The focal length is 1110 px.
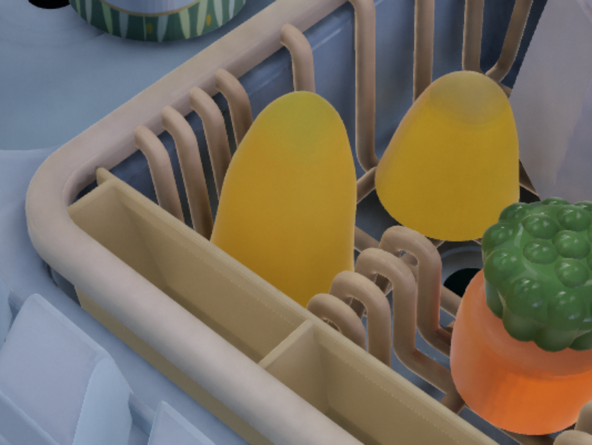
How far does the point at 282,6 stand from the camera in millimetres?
264

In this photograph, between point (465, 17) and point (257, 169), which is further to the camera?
point (465, 17)

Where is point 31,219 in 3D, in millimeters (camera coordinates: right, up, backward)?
(-52, 1, -218)

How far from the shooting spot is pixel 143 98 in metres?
0.24

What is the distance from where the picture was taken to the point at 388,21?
0.29 m

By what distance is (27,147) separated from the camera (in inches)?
12.51

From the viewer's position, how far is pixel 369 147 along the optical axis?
0.30 meters

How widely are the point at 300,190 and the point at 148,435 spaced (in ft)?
0.21

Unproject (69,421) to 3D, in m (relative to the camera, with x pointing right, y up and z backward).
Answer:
(-0.036, -0.031, -0.173)

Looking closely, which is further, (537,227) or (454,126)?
(454,126)

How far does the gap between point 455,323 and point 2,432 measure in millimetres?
100

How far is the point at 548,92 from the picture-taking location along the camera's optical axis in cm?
29.0

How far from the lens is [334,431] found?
0.19m

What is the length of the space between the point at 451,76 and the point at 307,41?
4.0 cm

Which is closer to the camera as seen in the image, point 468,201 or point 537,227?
point 537,227

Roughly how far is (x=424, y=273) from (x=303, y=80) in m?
0.06

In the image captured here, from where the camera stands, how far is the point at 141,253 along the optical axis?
0.25 meters
